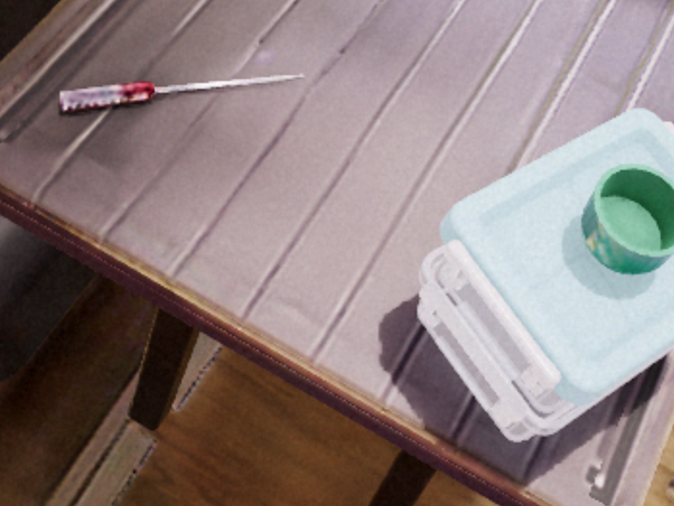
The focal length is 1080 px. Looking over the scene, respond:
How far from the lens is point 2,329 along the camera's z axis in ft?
2.949

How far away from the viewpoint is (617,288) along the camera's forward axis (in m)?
0.416

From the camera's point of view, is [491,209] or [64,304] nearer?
[491,209]

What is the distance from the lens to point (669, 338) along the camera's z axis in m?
0.403

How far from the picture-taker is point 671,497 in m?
1.133

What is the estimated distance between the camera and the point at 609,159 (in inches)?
17.51

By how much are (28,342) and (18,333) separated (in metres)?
0.039

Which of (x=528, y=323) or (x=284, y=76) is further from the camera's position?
(x=284, y=76)

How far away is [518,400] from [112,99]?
0.227 m

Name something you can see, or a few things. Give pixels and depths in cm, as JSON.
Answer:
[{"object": "plastic box", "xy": [476, 319], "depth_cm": 43.8}, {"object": "screwdriver", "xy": [80, 97], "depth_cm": 49.3}]

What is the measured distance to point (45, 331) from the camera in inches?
39.25

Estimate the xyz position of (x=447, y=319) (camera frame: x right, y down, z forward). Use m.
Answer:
(0.044, 0.027, 0.434)

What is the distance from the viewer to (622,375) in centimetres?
39.3

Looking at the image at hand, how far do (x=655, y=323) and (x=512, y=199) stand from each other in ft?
0.238

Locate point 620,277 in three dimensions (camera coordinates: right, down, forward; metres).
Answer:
(0.112, 0.010, 0.418)

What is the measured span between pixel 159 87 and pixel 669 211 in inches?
9.39

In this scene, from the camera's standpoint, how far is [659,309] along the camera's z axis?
415 millimetres
